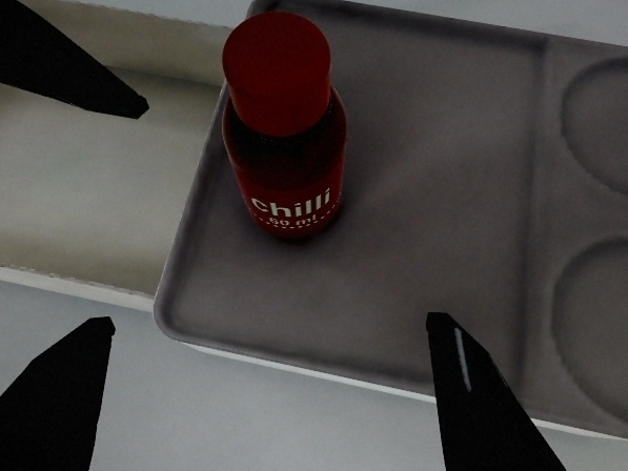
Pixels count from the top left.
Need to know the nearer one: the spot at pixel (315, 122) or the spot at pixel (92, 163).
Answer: That's the spot at pixel (315, 122).
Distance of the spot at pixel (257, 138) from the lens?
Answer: The spot at pixel (257, 138) sits about 6.0 inches away.
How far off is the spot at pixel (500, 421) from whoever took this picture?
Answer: Looks like 3.4 inches.
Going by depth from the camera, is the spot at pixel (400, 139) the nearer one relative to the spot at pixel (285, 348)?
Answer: no
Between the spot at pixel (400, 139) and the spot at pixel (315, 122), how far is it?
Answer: Straight line: 4.1 inches.
